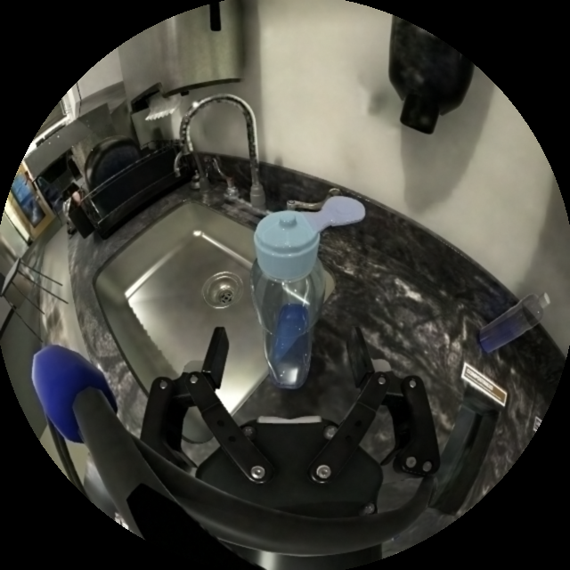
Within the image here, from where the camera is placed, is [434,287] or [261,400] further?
[434,287]

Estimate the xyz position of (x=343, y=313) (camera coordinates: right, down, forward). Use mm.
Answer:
(98, 47, 325)

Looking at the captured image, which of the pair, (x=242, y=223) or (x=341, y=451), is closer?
(x=341, y=451)

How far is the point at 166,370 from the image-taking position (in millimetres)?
387

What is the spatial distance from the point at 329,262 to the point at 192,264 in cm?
42.0

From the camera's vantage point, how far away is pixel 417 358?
0.894ft

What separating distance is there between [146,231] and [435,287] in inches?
30.31

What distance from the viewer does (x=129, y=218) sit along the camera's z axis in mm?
497

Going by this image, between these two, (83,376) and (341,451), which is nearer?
(83,376)

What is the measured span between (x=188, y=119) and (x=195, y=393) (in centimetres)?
39.0

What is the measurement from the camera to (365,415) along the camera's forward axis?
0.235 feet

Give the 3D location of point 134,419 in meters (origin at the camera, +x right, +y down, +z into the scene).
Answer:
(-0.248, 0.222, 0.209)

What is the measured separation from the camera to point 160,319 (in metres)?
0.470

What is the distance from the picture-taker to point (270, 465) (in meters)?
0.056

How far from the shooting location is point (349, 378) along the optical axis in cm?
26.4

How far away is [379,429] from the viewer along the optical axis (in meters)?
0.215

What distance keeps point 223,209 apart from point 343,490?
56.0 centimetres
